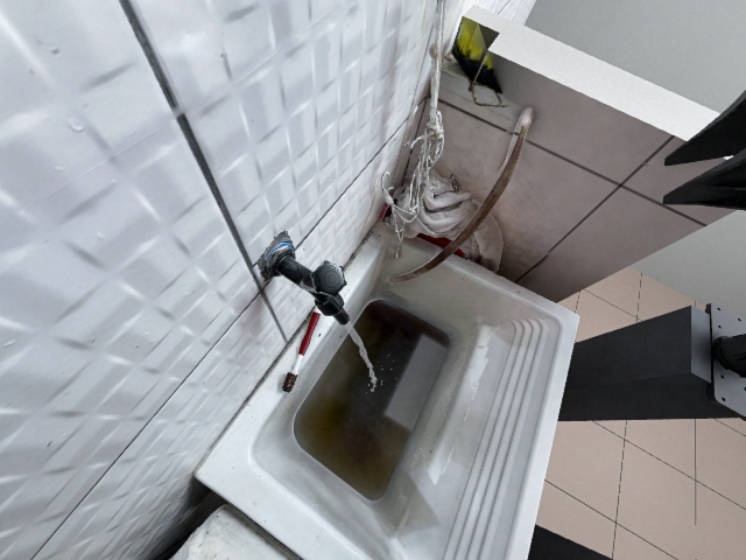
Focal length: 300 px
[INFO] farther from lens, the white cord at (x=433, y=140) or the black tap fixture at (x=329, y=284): The white cord.
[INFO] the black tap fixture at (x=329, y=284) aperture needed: 3 centimeters.
